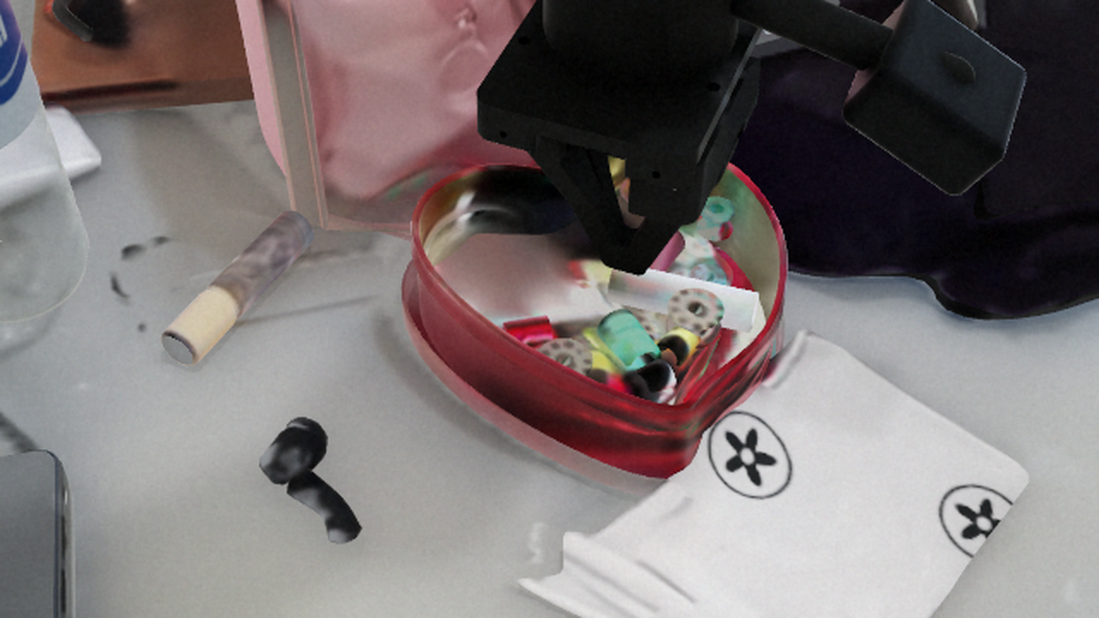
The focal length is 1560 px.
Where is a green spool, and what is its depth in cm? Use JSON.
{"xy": [629, 337], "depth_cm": 51.2}
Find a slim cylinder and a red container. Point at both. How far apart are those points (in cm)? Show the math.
Slim cylinder: at (232, 290), depth ≈ 55.2 cm
Red container: at (476, 397), depth ≈ 52.4 cm
Difference in the image plane ≈ 9.4 cm
Depth difference = 55.2 - 52.4 = 2.8 cm
Distance = √(difference in the image plane² + depth difference²) = √(9.4² + 2.8²) = 9.8 cm
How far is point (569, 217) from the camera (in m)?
0.570
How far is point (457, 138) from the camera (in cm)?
56.4
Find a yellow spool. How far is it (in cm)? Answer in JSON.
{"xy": [687, 344], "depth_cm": 51.7}
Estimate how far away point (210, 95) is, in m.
0.642
